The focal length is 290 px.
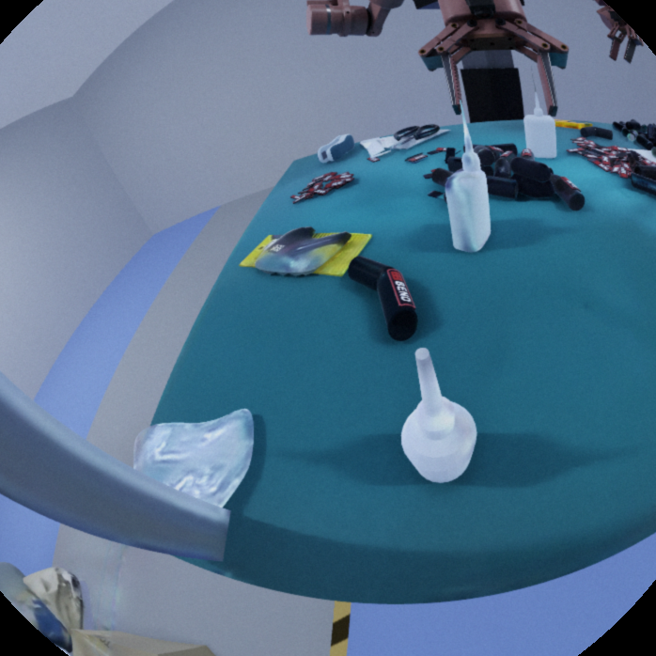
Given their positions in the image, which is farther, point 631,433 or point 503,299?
point 503,299

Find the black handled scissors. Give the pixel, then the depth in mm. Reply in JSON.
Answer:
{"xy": [417, 132], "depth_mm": 486}

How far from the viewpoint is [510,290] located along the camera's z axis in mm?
186

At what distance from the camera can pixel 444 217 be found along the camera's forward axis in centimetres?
27.4

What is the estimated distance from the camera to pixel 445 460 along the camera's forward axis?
0.087m

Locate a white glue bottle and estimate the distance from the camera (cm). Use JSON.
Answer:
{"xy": [473, 230], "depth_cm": 21.0}

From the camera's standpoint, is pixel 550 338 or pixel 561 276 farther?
pixel 561 276

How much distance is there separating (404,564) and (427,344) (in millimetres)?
131

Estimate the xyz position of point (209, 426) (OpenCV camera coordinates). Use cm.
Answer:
(-8.1, 6.8, 18.1)

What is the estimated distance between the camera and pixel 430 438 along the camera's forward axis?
0.085m

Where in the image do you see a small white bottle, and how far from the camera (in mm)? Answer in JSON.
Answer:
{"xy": [447, 453], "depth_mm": 86}

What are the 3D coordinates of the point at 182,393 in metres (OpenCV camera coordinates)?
(-0.123, 0.057, 0.224)

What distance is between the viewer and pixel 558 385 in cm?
13.0

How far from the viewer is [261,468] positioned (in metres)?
0.160

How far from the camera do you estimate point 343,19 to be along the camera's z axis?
0.963ft

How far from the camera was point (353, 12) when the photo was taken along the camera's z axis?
285 mm

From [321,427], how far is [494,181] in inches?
11.97

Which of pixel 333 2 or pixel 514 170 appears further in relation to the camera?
pixel 333 2

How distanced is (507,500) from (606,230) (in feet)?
0.896

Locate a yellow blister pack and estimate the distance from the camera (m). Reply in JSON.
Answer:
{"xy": [297, 246], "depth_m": 0.295}

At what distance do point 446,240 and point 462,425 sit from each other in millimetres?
207
